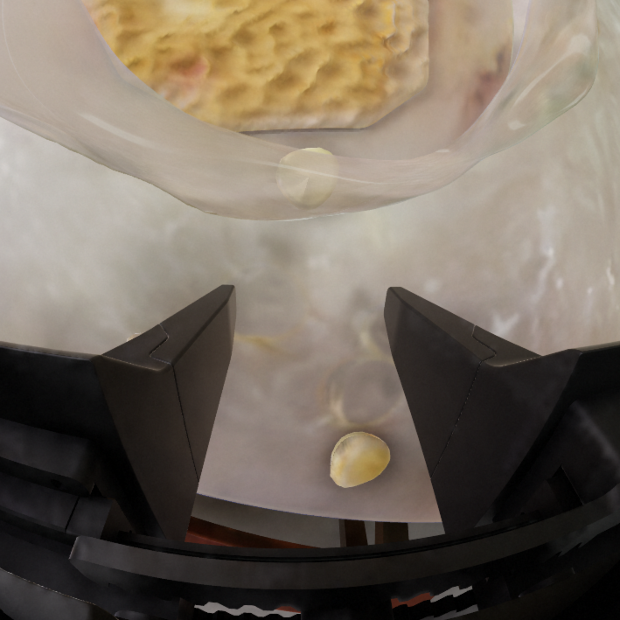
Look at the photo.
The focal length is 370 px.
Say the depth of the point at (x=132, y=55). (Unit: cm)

10.6 centimeters

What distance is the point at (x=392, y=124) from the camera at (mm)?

126 millimeters

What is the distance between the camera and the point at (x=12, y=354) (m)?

0.036 meters

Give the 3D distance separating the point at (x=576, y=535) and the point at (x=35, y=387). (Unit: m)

0.071 meters

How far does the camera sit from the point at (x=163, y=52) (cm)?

10.6 centimeters

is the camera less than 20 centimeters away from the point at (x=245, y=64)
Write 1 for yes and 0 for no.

1

